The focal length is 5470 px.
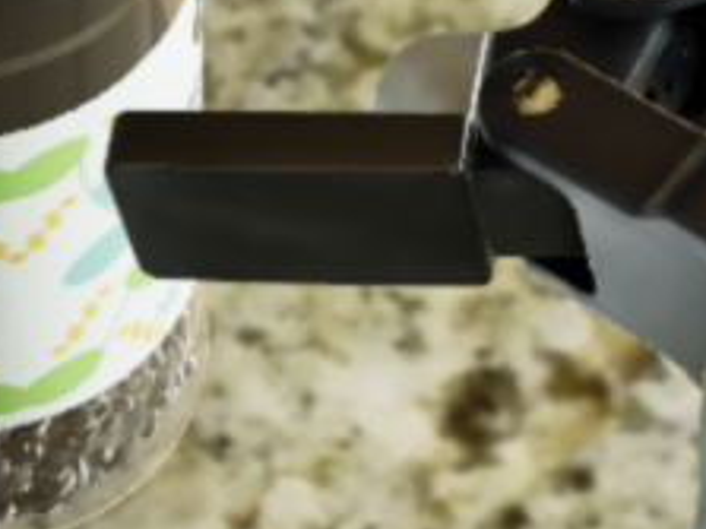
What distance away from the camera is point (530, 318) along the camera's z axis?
2.553ft

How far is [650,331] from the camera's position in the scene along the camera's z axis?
553mm

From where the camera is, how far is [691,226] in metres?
0.53

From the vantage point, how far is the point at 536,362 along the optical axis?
2.539 feet

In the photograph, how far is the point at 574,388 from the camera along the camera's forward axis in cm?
77.2

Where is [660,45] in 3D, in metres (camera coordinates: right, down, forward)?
(0.031, -0.022, 0.555)

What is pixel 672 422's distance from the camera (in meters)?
0.77

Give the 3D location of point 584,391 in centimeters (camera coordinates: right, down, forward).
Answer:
(3.3, 1.8, 77.1)

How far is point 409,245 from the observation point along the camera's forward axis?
55.7cm

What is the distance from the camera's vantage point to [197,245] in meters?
0.56

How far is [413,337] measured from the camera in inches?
30.55
